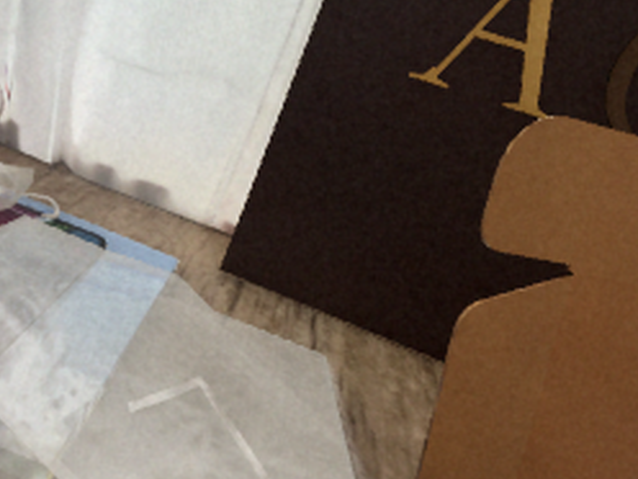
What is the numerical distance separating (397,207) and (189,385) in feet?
0.77

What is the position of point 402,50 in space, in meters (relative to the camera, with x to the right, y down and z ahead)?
(0.053, -0.145, 0.384)

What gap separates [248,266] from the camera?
1.365 ft

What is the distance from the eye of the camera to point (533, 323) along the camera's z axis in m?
0.19

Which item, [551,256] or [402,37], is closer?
[551,256]

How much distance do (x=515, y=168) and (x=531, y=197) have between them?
12 mm

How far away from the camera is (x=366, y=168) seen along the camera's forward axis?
0.40 meters

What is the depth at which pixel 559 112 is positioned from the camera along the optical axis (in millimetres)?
400

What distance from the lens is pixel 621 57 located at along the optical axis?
0.39m

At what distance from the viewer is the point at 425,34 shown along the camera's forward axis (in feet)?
1.26

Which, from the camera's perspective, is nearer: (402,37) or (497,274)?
(402,37)

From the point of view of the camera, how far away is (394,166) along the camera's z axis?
15.86 inches

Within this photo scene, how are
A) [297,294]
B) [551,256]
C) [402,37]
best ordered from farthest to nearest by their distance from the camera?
1. [297,294]
2. [402,37]
3. [551,256]

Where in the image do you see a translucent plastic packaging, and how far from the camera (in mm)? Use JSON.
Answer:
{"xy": [81, 323], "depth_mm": 242}

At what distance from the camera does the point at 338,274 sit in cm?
42.1

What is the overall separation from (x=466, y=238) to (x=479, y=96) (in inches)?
4.36

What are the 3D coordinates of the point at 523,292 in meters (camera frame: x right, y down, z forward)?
(0.065, 0.020, 0.184)

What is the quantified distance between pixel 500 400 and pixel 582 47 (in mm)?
303
